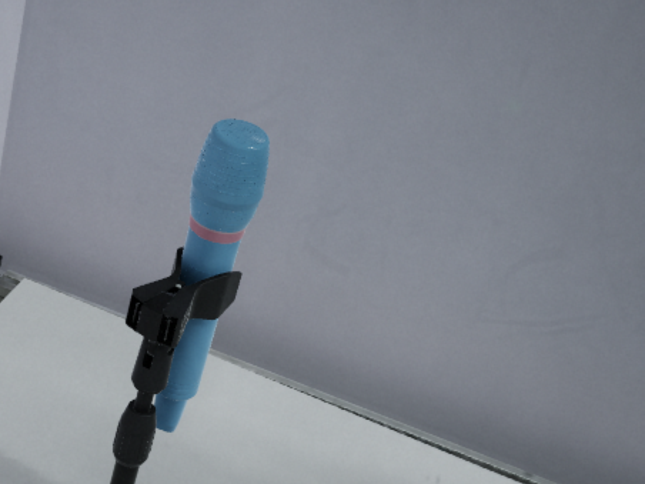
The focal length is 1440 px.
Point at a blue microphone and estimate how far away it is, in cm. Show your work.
Location: (229, 203)
Opposite edges: (213, 275), (237, 120)
Size in the image = sqrt((237 - 213)**2 + (275 - 120)**2) = 157 px
True size ~ 10.0 cm
Distance = focal length * true size / size in the image = 1440 * 10.0 / 157 = 91.7 cm
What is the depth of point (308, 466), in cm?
118.6
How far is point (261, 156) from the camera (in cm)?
86.9
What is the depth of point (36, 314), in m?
1.27
